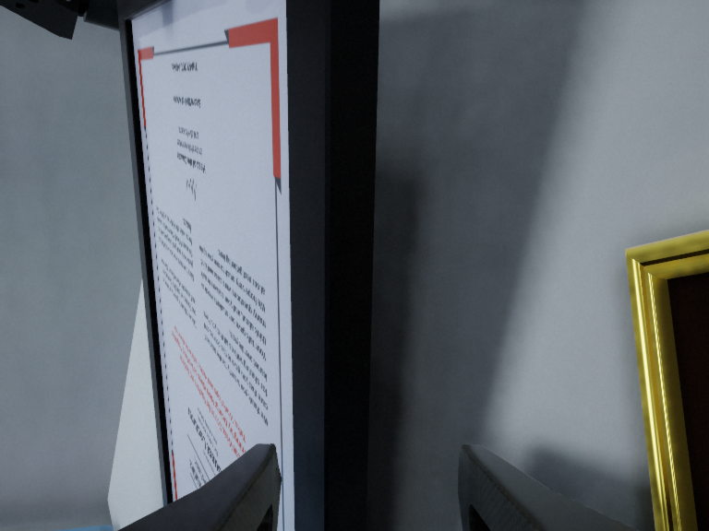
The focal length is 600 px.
Input: Which is further off, the point at column 683, row 442 or the point at column 167, row 356? Reply in plain English.
Output: Comparing how far the point at column 683, row 442 and the point at column 167, row 356 are from the camera, the farther is the point at column 167, row 356.
Input: Please identify which of the point at column 600, row 230 and the point at column 122, row 49 is nearest the camera. Reply in plain English.
Output: Between the point at column 600, row 230 and the point at column 122, row 49, the one that comes first in depth is the point at column 600, row 230.
Input: Give me the depth of the point at column 682, row 474. (in meters) Reply in plain English.
Output: The distance between the camera and the point at column 682, row 474 comes out to 0.109 meters.
Input: Tell me the distance between the camera and the point at column 345, row 251. (in meters) Reply in plain English.
Output: The range from the camera to the point at column 345, row 251 is 0.123 meters.
Input: What's the camera depth reading for the point at column 248, row 220? (in meters) Reply in plain English.
Output: The distance between the lens and the point at column 248, row 220 is 0.174 meters.
Input: Kindly provide the distance between the point at column 248, row 220 and the point at column 167, row 356. (in meters) Reply in plain English.
Output: The estimated distance from the point at column 167, row 356 to the point at column 248, row 220 is 0.185 meters.
